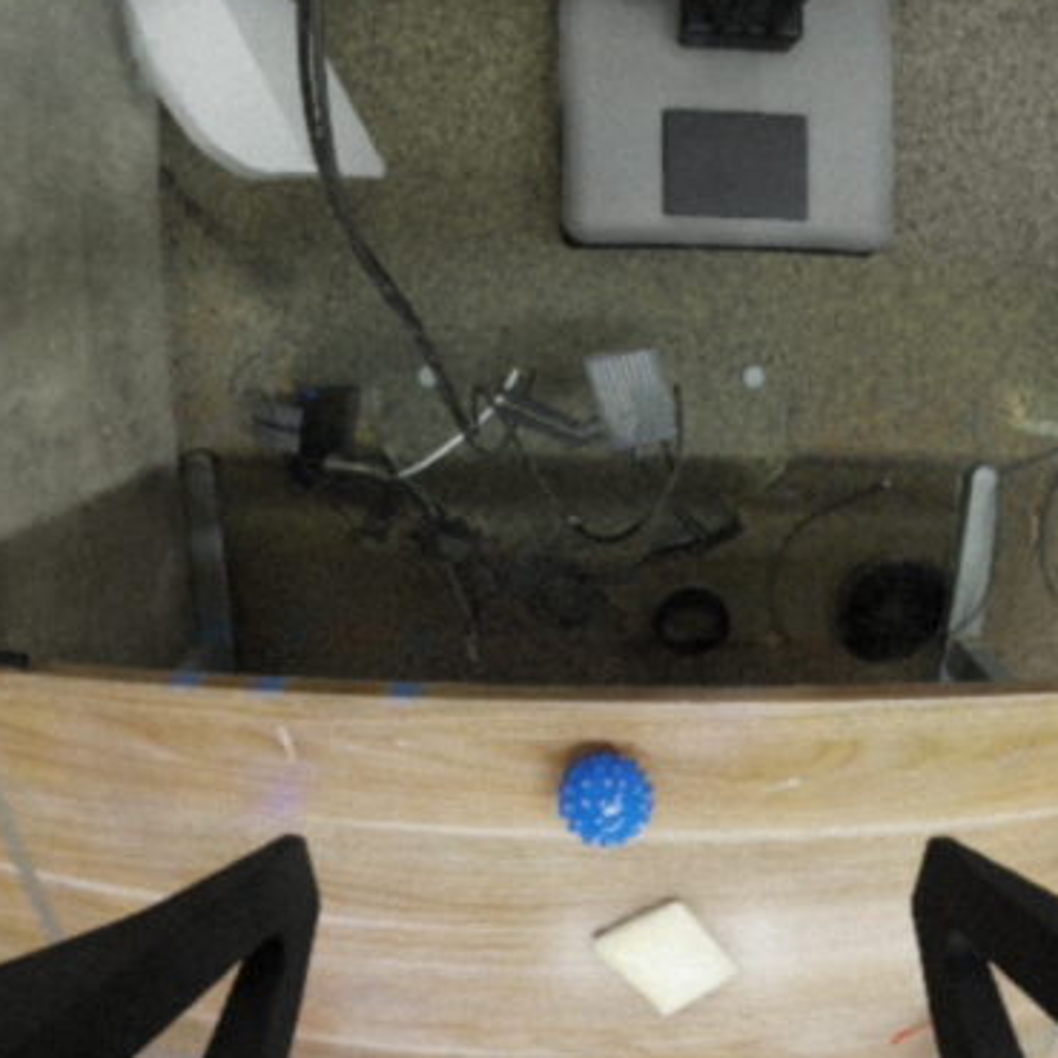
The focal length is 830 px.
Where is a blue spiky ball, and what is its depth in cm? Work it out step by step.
Location: (603, 798)
Endpoints: (559, 799), (650, 799)
Size in pixels = 650 - 559 = 91 px
Physical size ~ 5.9 cm
Distance from the camera = focal length * physical size / size in pixels = 830 * 5.9 / 91 = 53.8 cm
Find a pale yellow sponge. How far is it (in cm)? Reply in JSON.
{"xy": [666, 979], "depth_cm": 61.5}
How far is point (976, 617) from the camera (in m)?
1.428
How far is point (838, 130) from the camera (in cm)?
100.5
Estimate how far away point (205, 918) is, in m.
0.080
